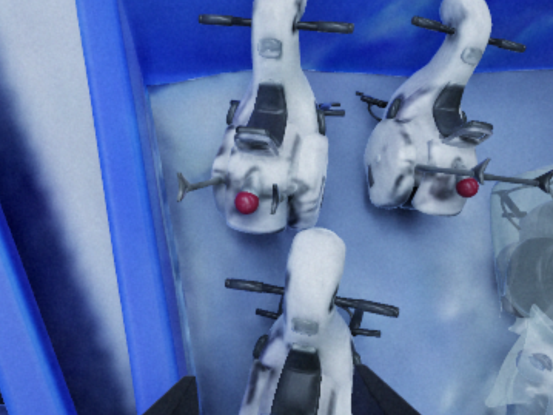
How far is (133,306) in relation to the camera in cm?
15.9

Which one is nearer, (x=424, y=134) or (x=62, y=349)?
(x=62, y=349)

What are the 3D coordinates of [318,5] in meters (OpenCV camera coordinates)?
(0.025, -0.114, 0.253)

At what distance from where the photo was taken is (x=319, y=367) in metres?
0.19

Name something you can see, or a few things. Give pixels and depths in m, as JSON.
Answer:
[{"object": "white toy motorbike", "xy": [282, 150], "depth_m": 0.215}]

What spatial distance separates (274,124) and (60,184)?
0.13 m

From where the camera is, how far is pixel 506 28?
0.31 meters

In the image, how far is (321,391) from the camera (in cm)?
19.1

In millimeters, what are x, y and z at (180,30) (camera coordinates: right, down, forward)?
(-52, -98, 247)

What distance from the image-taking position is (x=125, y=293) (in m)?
0.16

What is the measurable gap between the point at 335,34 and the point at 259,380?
8.41 inches

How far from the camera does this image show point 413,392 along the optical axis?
0.27m

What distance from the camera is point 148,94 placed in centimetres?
26.8

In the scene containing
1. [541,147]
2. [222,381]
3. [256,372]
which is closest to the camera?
[256,372]

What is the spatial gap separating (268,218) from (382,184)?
0.09 metres

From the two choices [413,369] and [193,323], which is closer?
[193,323]

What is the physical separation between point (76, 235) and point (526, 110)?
0.36m

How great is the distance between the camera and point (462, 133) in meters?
0.23
